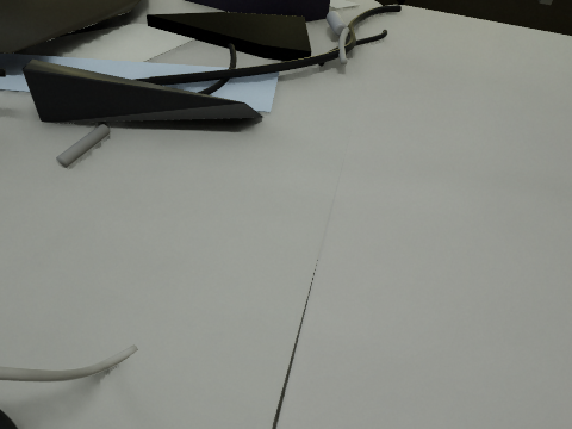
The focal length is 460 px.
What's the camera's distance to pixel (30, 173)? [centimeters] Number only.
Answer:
26.9
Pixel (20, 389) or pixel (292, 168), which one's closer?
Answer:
pixel (20, 389)
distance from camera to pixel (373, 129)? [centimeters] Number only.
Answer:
33.2
